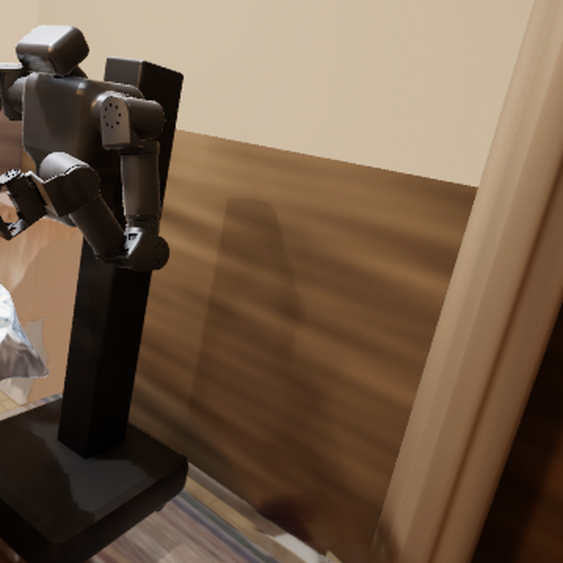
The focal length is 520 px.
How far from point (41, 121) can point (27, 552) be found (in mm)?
1100

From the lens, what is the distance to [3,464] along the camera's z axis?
4.834 feet

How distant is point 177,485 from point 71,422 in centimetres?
40.2

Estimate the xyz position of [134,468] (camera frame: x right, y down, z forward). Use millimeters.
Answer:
(-461, 576, 1614)

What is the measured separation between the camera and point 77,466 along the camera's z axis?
155.2cm

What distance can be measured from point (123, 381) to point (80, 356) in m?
0.164

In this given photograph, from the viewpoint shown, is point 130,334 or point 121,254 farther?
point 130,334

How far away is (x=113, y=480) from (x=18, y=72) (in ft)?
3.871

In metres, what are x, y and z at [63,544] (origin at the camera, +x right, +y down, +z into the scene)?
(-0.548, 0.658, 1.290)

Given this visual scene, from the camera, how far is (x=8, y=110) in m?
1.301

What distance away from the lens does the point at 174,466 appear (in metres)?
1.686

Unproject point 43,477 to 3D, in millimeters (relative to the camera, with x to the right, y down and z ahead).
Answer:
(-689, 563, 1469)

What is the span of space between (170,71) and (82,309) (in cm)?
73.8

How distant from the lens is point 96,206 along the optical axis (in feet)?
3.254

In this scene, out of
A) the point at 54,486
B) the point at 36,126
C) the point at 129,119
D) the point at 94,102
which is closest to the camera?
the point at 129,119

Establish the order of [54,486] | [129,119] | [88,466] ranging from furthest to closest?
[88,466] → [54,486] → [129,119]

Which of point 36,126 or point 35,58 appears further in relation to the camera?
point 36,126

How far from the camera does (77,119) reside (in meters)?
1.141

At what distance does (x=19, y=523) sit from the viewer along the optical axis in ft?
4.349

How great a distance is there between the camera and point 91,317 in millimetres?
1502

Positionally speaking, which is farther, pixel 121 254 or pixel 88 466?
pixel 88 466

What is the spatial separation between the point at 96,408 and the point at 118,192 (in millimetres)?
675

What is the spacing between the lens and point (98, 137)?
1.176 meters
